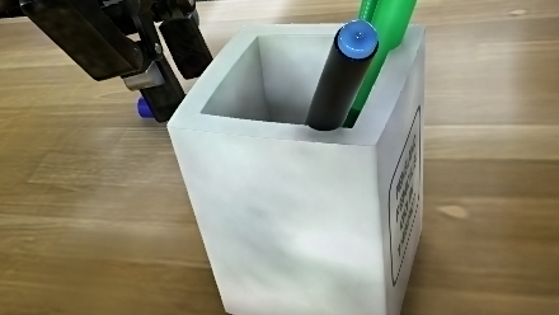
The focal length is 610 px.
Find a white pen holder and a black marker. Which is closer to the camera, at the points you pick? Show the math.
White pen holder: at (343, 226), depth ~ 18.9 cm
Black marker: at (344, 59), depth ~ 13.9 cm
Comparison: 13.9 < 18.9
Closer to the camera: black marker
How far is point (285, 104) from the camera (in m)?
0.246
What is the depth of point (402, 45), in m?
0.198
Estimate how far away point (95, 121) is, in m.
0.395
